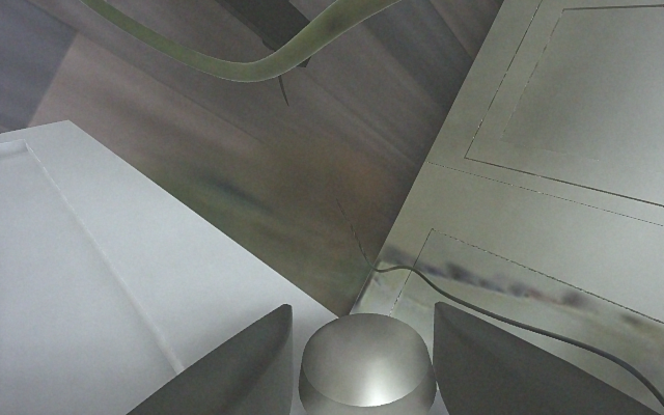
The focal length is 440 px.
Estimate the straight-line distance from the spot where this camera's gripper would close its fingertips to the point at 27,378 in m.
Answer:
0.12

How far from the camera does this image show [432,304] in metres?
0.89

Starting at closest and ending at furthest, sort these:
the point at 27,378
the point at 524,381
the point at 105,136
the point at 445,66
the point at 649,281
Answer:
the point at 524,381 → the point at 27,378 → the point at 105,136 → the point at 649,281 → the point at 445,66

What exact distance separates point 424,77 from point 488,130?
0.19m

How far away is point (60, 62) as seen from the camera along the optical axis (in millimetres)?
571

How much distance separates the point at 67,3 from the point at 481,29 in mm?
907

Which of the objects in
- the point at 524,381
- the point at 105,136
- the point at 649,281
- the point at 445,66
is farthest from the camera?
the point at 445,66

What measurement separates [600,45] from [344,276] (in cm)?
71.0

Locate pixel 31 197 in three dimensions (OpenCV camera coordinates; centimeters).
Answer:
(-21.1, -0.7, 31.0)

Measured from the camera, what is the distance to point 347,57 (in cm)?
85.9

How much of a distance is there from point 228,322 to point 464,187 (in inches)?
33.61

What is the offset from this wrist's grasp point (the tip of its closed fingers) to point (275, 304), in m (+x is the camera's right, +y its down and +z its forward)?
(-0.027, 0.002, 0.054)

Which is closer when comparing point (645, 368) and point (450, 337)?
point (450, 337)

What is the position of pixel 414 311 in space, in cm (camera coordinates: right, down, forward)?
(17.0, 21.5, 91.3)

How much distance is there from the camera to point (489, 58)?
1.01m

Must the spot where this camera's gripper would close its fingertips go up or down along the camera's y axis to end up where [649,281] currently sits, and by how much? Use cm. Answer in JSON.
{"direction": "down", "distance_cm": 8.1}

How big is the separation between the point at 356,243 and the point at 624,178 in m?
0.54

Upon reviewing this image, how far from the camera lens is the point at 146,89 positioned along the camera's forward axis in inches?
25.44

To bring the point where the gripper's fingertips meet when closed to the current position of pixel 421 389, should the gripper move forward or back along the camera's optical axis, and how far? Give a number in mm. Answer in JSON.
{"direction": "back", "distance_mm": 21}

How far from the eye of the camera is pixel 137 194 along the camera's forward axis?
0.27m

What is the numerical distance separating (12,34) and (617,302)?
919 mm

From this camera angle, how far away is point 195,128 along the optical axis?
709 mm

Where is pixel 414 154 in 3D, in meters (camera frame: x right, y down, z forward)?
(0.200, -0.130, 1.072)

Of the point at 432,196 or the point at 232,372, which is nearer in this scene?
the point at 232,372

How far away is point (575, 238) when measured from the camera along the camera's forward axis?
763mm

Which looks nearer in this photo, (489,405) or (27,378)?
(489,405)

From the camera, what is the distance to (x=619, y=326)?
0.68 metres
